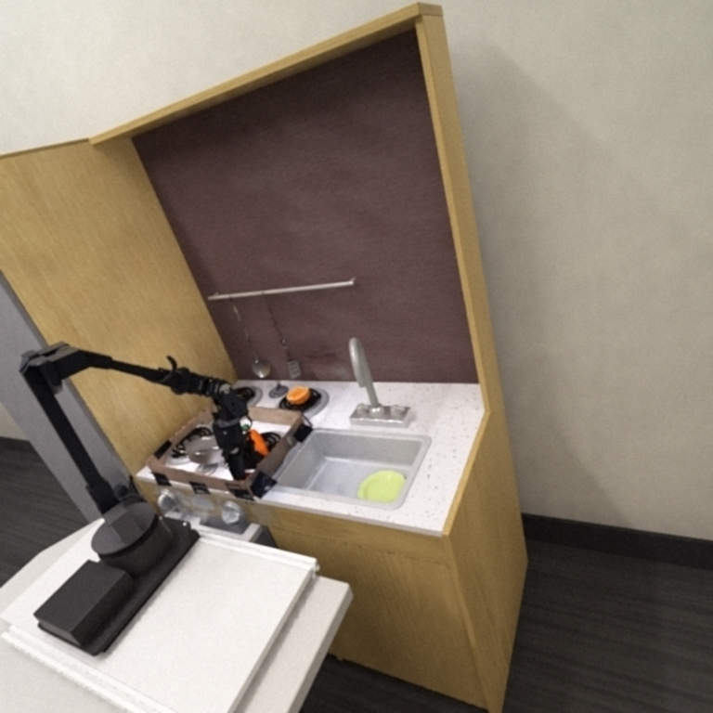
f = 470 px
Is the tap spout near [355, 346] nearer the camera than the silver metal pot near [198, 448] is?
yes

The surface at [553, 199] or the surface at [703, 91], farther from camera? Answer in a sentence.
Between the surface at [553, 199] and the surface at [703, 91], the greater distance from the camera belongs to the surface at [553, 199].

Farther one, the surface at [71, 615] or the cardboard fence near [264, 466]? Answer in a sentence.
Comparing the cardboard fence near [264, 466] and the surface at [71, 615], the more distant object is the cardboard fence near [264, 466].

What's the z-distance of the surface at [66, 52] from the camera (inches)? Round it. Answer in a sentence.
The surface at [66, 52] lies at roughly 44 inches from the camera.

Next, the distance between the tap spout near [355, 346] and the silver metal pot near [198, 448]. I need it in inches. Round it. Answer in a sentence.
The real-world distance between the tap spout near [355, 346] and the silver metal pot near [198, 448] is approximately 18 inches.

